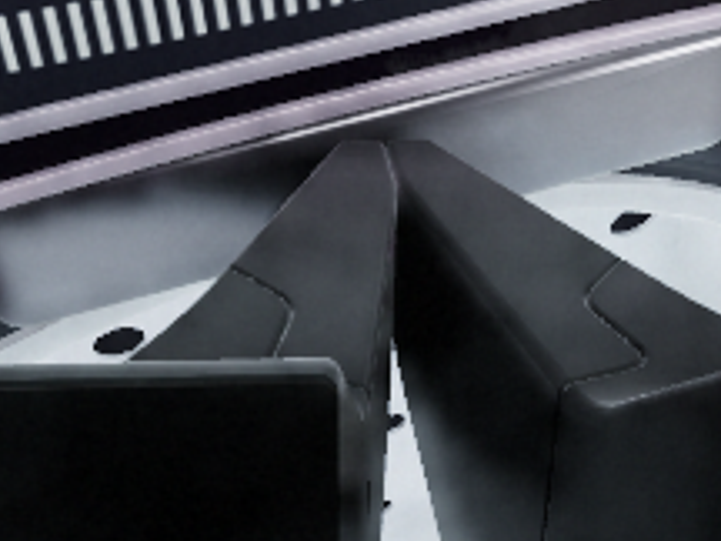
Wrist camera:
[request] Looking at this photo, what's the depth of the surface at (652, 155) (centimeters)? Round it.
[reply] Around 12 cm.
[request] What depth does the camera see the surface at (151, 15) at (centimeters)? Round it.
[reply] Looks like 9 cm.
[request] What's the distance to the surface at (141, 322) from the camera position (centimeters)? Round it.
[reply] The surface at (141, 322) sits about 23 cm away.
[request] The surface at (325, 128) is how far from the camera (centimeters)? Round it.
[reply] It's about 11 cm away.
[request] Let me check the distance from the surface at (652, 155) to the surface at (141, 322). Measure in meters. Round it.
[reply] Estimated: 0.13 m.
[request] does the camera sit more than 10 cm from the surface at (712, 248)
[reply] Yes
